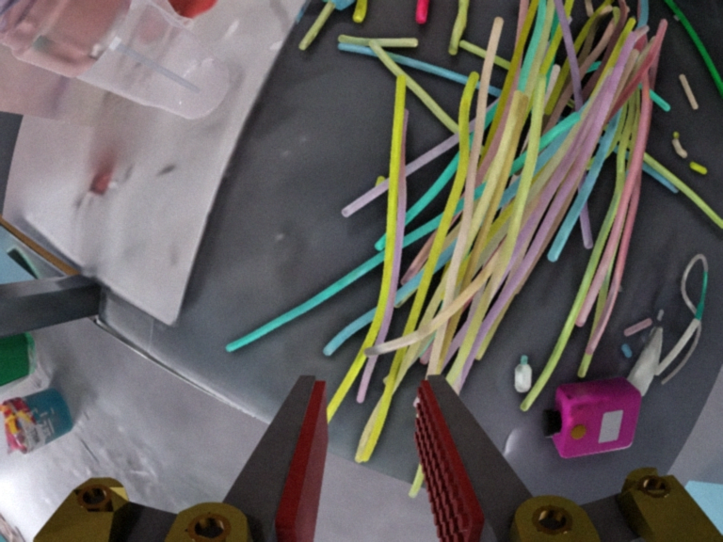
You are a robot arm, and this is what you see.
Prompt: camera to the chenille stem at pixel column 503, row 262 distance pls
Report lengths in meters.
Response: 0.220 meters

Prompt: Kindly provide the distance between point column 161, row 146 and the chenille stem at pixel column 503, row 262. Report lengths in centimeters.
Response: 30.6 centimeters

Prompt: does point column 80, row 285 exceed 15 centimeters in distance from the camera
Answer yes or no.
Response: yes

